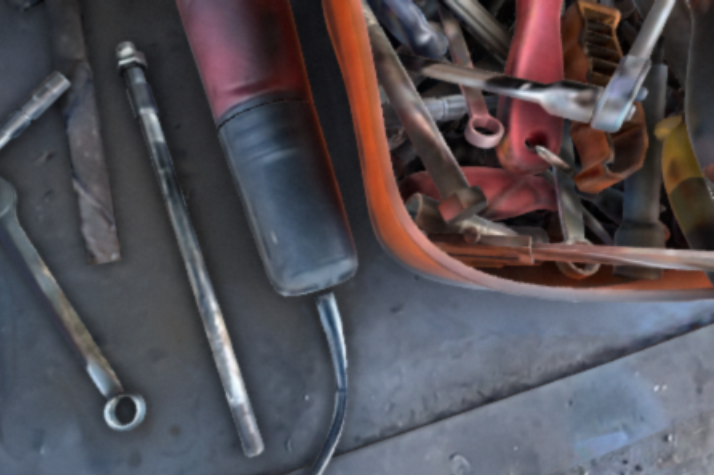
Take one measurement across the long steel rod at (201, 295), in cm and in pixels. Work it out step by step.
Actual span ≈ 27.8 cm
Edges: (123, 41), (251, 457)
Apparent span = √((251 - 123)² + (457 - 41)²) = 435 px
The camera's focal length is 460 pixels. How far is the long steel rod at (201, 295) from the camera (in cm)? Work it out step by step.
Depth = focal length × actual span / apparent span = 460 × 27.8 / 435 = 29.4 cm
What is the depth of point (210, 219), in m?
0.31
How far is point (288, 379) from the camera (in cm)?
29.8
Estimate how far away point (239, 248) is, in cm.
30.6
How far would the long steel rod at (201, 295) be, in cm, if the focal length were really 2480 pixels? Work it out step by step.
Depth = focal length × actual span / apparent span = 2480 × 27.8 / 435 = 158.5 cm
